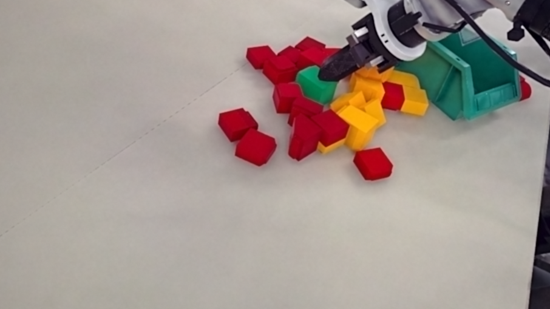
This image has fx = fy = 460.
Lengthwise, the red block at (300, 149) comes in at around 4.6 cm.
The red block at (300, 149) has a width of 3.2 cm.
